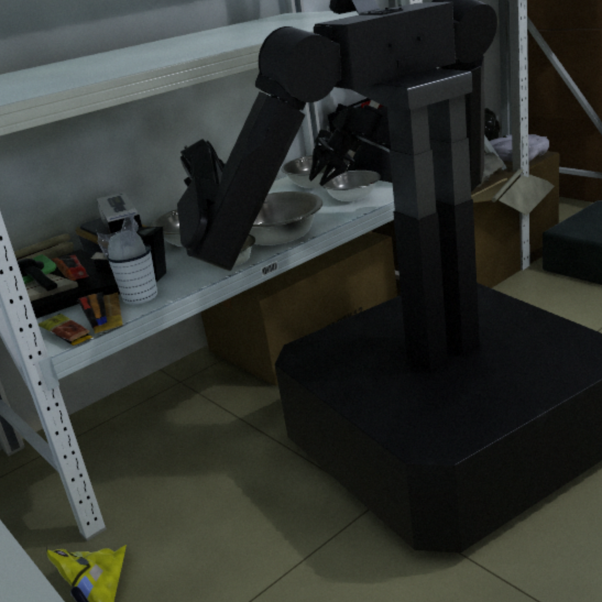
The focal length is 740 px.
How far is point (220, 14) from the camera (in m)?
2.098
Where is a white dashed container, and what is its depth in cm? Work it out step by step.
Location: (134, 274)
Edge pixels: (116, 282), (154, 269)
Span in the image = √((154 - 116)² + (282 - 269)²) = 40 px
Actual span ≈ 8.4 cm
Depth = focal length · actual span / span in the image = 740 · 8.4 / 40 = 155.4 cm
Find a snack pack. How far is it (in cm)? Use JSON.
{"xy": [64, 325], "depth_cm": 152.3}
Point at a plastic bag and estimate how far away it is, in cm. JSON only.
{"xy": [112, 247], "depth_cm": 157.1}
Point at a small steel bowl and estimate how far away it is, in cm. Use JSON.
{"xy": [345, 182], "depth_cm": 214.6}
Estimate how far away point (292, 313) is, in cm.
204.5
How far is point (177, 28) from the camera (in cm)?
201.9
